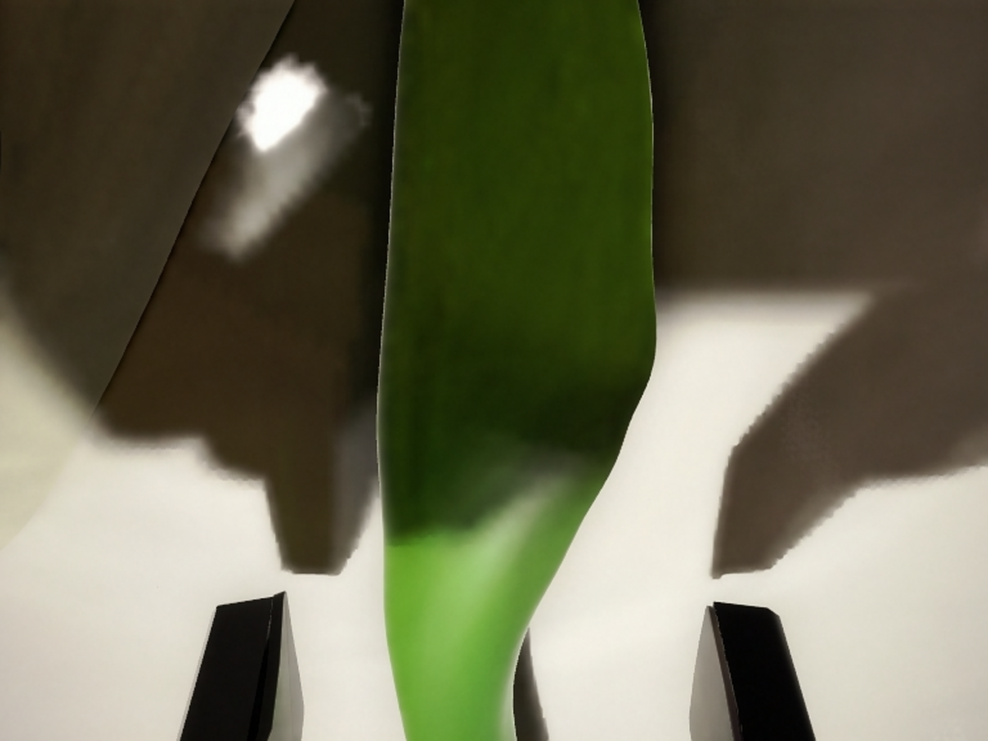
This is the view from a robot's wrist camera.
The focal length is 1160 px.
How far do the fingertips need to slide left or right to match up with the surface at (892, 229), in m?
right by 0.035 m
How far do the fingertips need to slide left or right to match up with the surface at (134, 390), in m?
left by 0.037 m
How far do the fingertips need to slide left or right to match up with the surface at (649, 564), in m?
right by 0.018 m
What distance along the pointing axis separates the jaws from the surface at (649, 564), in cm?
~1.2 cm
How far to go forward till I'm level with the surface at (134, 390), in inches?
~0.4 in
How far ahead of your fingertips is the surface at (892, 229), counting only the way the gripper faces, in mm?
~10 mm
